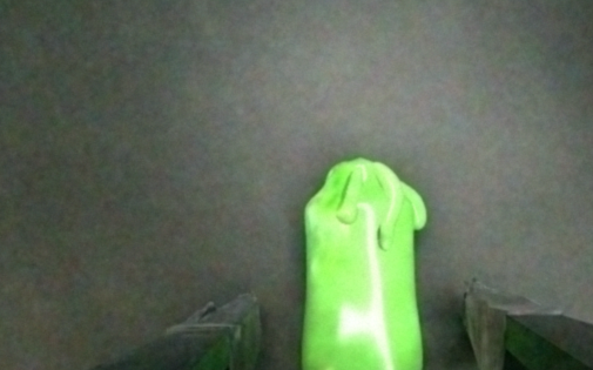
Estimate depth: the green toy vegetable located at column 357, row 367. Use centimetres.
12.5 cm
Can you tell how far the point at column 494, row 42 is from the camera, in centimetres?
16.3 cm
Based on this photo, what's the distance between the point at column 349, row 233 and the green toy vegetable located at column 357, row 367, in centimetres?
3.2 cm
